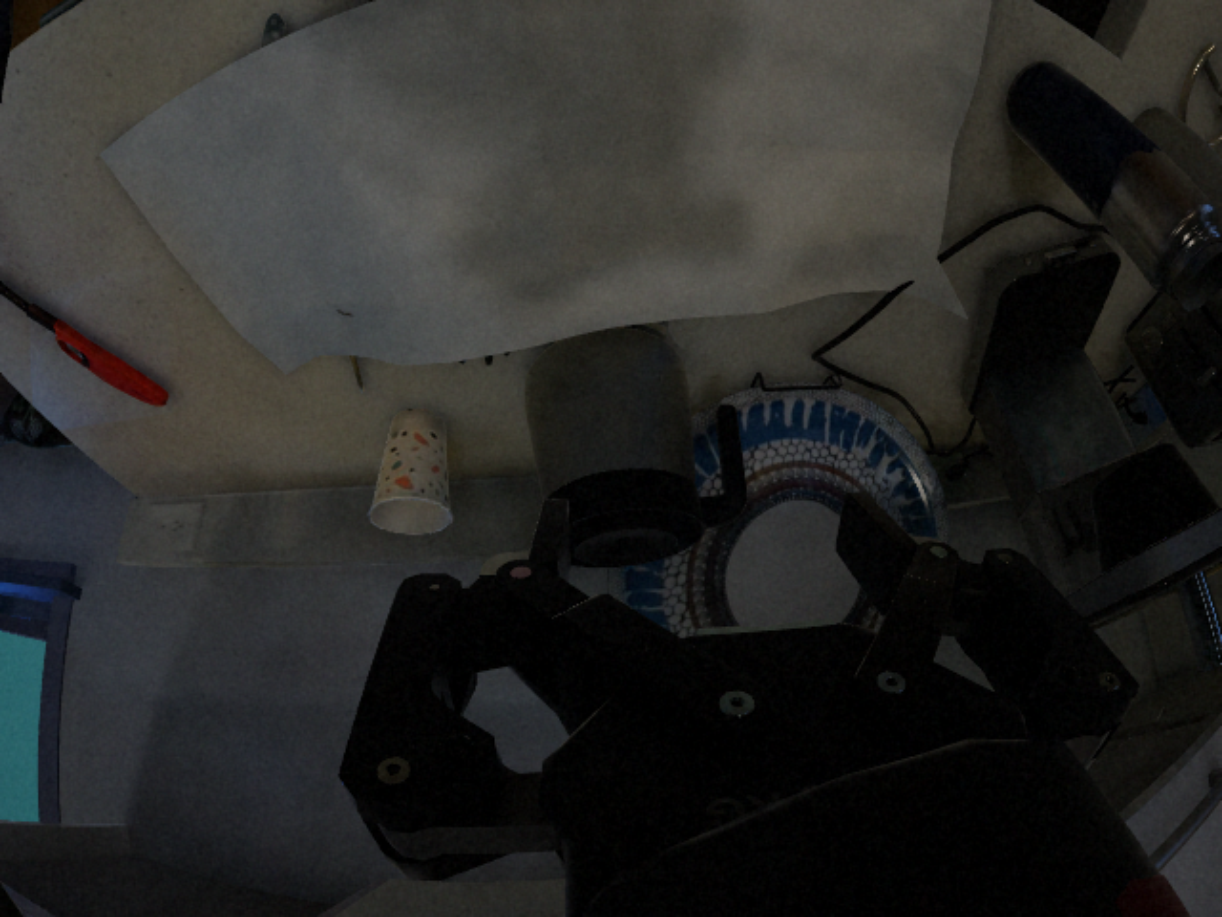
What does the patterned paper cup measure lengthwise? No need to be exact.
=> 0.13 m.
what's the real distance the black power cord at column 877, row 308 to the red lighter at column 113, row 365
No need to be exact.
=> 0.73 m.
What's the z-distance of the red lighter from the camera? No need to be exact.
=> 0.36 m.
